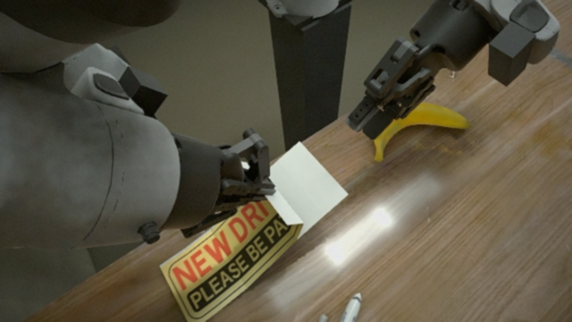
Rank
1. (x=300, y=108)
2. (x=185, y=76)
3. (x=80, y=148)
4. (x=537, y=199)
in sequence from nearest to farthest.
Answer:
(x=80, y=148) → (x=537, y=199) → (x=300, y=108) → (x=185, y=76)

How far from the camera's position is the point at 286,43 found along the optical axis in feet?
2.616

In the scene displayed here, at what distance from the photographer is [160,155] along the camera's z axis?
0.193 metres

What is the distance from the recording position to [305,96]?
0.882 metres

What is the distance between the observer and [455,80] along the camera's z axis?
60.1 centimetres

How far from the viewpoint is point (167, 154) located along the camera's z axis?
0.198 metres

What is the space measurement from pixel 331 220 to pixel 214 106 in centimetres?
140.0

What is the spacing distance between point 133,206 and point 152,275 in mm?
327

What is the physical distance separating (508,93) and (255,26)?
1.766 m

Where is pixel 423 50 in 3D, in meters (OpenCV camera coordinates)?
(0.144, -0.116, 0.336)

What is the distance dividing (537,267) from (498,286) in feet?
0.206

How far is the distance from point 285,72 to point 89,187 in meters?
0.791

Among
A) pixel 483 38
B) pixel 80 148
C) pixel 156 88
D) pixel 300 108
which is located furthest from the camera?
pixel 300 108

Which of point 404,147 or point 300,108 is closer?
point 404,147

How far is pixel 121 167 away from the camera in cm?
16.9

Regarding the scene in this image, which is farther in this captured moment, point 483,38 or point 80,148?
point 483,38

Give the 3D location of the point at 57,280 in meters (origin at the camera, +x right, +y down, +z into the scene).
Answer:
(-0.754, 0.394, 1.058)

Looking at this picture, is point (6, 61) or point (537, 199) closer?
point (6, 61)

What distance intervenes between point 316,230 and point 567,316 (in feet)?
1.073

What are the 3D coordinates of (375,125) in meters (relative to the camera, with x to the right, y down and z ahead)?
(0.119, -0.047, 0.425)

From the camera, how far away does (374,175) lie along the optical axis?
51.2 cm

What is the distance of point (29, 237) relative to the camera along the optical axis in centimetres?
15.1

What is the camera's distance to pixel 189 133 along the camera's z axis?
5.460 feet
